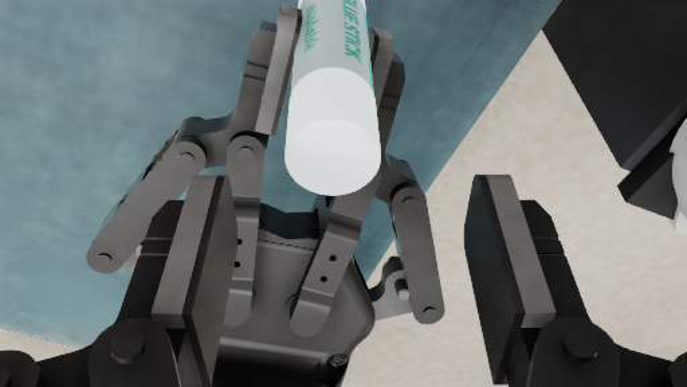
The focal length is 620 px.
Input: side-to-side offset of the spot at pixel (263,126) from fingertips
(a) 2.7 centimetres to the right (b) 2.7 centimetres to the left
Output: (b)
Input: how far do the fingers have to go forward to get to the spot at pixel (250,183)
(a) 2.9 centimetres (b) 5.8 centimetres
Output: (b)
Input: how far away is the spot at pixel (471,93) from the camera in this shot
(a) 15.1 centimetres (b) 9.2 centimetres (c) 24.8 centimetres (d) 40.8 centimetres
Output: (d)
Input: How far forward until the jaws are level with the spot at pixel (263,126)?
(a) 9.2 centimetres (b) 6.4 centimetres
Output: (b)
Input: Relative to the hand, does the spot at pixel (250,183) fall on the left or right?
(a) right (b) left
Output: (b)
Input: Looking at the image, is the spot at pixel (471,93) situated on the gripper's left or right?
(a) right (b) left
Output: (a)
